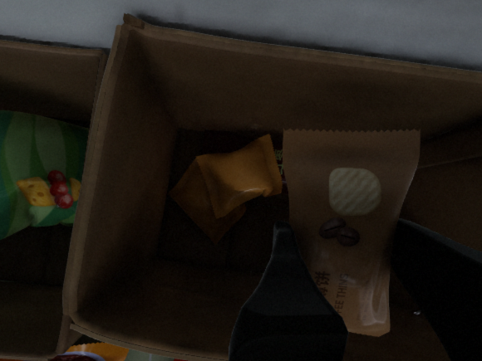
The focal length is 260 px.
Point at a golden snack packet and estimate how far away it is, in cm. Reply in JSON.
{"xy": [241, 178], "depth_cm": 24.2}
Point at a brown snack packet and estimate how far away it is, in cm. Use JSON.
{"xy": [336, 173], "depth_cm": 10.3}
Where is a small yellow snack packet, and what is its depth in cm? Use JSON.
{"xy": [185, 194], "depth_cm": 28.2}
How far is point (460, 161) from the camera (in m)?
0.21
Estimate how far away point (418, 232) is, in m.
0.10
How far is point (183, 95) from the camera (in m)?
0.22
